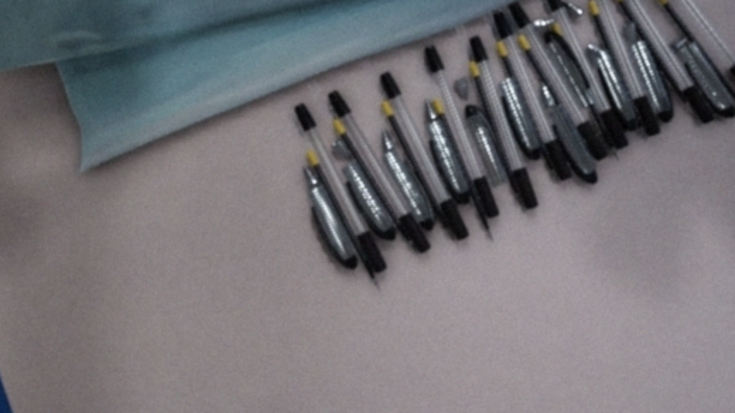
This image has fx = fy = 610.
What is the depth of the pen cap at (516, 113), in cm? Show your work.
Real span ≈ 5.9 cm
Opposite edges: (503, 80), (535, 161)
Span in the image = √((535 − 503)² + (161 − 80)²) = 87 px
Distance from the camera = focal length × real span ÷ span in the image = 610 × 5.9 ÷ 87 = 41.4 cm
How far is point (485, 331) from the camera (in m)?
0.417
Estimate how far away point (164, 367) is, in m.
0.403
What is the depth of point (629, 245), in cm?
42.7
